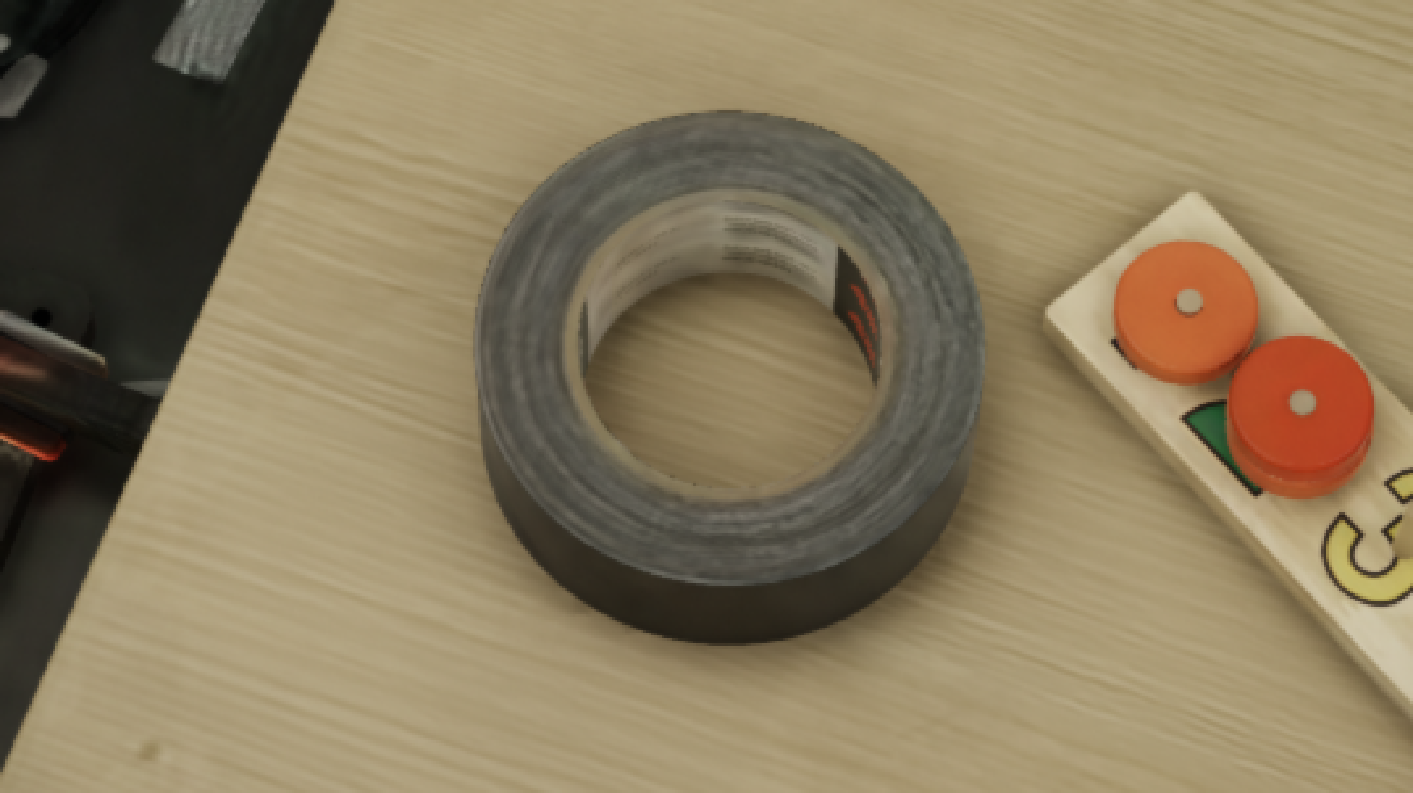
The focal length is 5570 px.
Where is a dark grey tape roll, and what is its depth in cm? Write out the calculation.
Location: (702, 166)
Edges: (728, 110), (728, 645)
Size in pixels = 645 - 110 = 535 px
Physical size ≈ 13.5 cm
Depth = focal length · physical size / size in pixels = 5570 · 13.5 / 535 = 140.6 cm
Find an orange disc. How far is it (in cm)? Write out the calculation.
Location: (1154, 298)
Edges: (1111, 312), (1258, 312)
Size in pixels = 1258 - 1111 = 147 px
Physical size ≈ 3.7 cm
Depth = focal length · physical size / size in pixels = 5570 · 3.7 / 147 = 140.2 cm
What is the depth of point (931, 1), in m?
1.473
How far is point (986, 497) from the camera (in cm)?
142.3
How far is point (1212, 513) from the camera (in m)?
1.423
